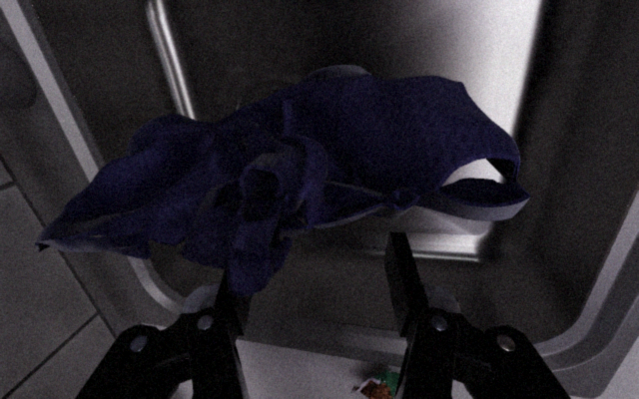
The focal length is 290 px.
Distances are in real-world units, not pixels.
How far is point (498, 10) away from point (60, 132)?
40.3 cm

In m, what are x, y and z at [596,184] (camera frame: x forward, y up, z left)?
(0.219, 0.012, -0.207)

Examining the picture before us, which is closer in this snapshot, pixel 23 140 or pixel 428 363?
pixel 428 363

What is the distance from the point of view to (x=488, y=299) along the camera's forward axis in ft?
1.036

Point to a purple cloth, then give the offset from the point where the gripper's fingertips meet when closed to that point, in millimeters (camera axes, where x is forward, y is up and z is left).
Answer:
(410, 126), offset (-11, 50, -39)

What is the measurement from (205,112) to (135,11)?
116 millimetres

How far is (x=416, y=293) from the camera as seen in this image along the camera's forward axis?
10.4cm

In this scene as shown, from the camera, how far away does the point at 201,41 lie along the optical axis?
32.8cm

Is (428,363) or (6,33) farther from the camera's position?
(6,33)

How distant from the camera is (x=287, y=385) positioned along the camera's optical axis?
0.394 meters

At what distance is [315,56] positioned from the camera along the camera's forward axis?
0.309 metres

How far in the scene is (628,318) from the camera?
0.718 feet

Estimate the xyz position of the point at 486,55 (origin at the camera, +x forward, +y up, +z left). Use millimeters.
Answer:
(270, 133, -154)

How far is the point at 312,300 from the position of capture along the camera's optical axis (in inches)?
13.43

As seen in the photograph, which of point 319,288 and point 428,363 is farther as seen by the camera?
point 319,288

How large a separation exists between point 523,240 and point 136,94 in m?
0.449

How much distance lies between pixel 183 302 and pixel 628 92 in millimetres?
455

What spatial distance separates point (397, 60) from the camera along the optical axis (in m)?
0.291
